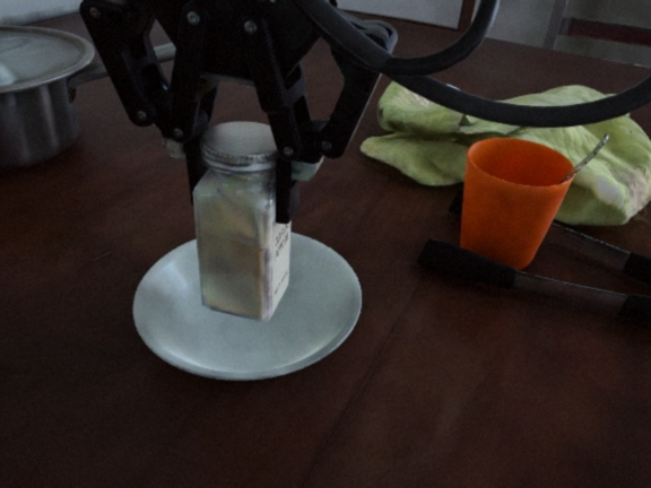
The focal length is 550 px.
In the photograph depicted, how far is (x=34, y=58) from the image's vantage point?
0.499 m

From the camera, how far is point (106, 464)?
0.924 ft

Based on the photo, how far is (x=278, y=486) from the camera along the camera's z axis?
275mm

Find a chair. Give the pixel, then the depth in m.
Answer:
[626,36], 1.232 m

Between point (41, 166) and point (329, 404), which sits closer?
point (329, 404)

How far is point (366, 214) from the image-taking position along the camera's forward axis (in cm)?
48.1

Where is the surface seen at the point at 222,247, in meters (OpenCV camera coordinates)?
(-0.054, 0.002, 0.291)

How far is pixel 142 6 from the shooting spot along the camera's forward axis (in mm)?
246

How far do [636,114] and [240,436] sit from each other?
2.194 ft

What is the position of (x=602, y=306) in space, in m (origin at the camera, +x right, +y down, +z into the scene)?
(0.197, 0.045, 0.383)

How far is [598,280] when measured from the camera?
0.419 metres

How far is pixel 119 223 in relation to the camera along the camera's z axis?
1.489 ft

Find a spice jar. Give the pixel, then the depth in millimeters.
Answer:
(258, 258), 288 millimeters

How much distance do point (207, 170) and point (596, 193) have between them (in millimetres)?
337

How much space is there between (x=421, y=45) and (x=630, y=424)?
0.736m

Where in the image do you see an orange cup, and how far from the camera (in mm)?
(492, 220), 387 mm

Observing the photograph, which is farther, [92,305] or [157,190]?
[157,190]

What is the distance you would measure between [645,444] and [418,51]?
0.717 meters

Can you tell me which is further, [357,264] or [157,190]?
[157,190]

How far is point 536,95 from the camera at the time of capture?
0.592 m

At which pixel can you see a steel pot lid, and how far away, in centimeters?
[5,58], 49.0 centimeters
